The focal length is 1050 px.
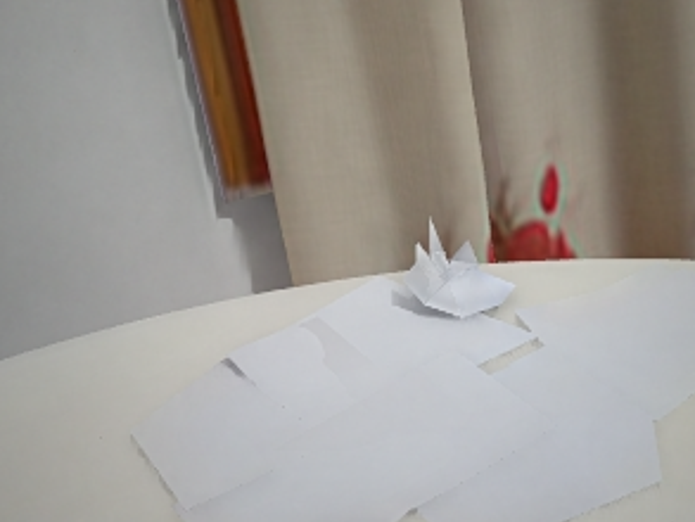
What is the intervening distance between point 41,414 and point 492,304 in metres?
0.220

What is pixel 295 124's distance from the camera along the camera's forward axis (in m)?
0.837

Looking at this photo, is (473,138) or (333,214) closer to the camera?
(473,138)

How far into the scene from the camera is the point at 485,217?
79.0 cm

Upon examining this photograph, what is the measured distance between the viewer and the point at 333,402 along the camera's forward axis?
17.84 inches

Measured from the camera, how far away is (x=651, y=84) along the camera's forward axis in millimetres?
843

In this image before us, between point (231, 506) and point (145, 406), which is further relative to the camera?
point (145, 406)

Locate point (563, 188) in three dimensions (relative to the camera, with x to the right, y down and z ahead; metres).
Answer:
(0.182, -0.061, 0.878)

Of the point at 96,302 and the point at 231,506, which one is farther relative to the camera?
the point at 96,302

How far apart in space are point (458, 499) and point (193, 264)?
57.1 centimetres

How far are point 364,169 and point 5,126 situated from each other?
0.930 ft

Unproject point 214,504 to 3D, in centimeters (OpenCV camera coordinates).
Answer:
(-5.0, 9.1, 39.7)

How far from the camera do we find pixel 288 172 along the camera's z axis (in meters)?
0.847

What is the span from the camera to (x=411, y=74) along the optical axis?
763mm

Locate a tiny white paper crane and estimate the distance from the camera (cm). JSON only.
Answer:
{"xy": [461, 290], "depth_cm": 51.5}

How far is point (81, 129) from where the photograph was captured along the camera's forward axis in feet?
2.799

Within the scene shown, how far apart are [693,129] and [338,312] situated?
1.421 feet

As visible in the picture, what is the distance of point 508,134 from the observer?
83.0 centimetres
